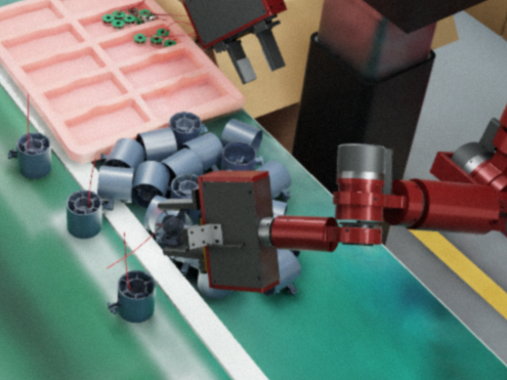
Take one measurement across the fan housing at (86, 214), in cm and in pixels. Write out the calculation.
Actual span ≈ 5.2 cm
Endpoints: (66, 214), (101, 214)
Span in the image = 101 - 66 = 35 px
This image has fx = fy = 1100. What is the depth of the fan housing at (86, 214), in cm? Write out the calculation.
Depth = focal length · actual span / span in the image = 1100 · 5.2 / 35 = 163.4 cm
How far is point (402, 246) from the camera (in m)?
2.628
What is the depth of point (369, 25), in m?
1.789
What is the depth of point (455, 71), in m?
3.129
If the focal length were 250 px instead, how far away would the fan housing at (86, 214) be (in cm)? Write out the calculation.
Depth = focal length · actual span / span in the image = 250 · 5.2 / 35 = 37.1 cm
